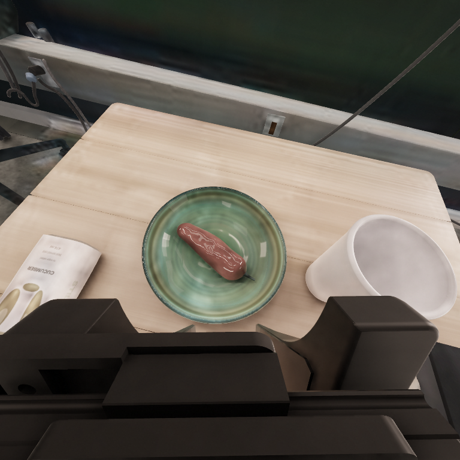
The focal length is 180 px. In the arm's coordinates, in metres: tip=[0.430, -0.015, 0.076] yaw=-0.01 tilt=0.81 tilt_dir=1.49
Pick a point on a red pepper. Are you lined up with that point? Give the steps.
Red pepper: pixel (215, 258)
Where the gripper would land if it went straight down: (219, 322)
Offset right in the image ≈ -0.009 m
Offset up in the image ≈ 0.082 m
Image right, in the arm's axes = (cos(yaw), sin(yaw)) = (cos(-0.01), sin(-0.01)) = (1.000, -0.010)
Image up, in the arm's axes = (-sin(yaw), cos(yaw)) = (0.010, 1.000)
Move = offset right · image right + offset up · image up = -0.009 · (1.000, -0.010) + 0.082 · (0.010, 1.000) = (-0.008, 0.082) m
Goal = tip + move = (0.430, -0.015) + (-0.008, 0.082) = (0.422, 0.067) m
Length of the move = √((-0.008)² + 0.082²) = 0.082 m
Lined up (within 0.02 m)? 0.082 ≥ 0.02, so no
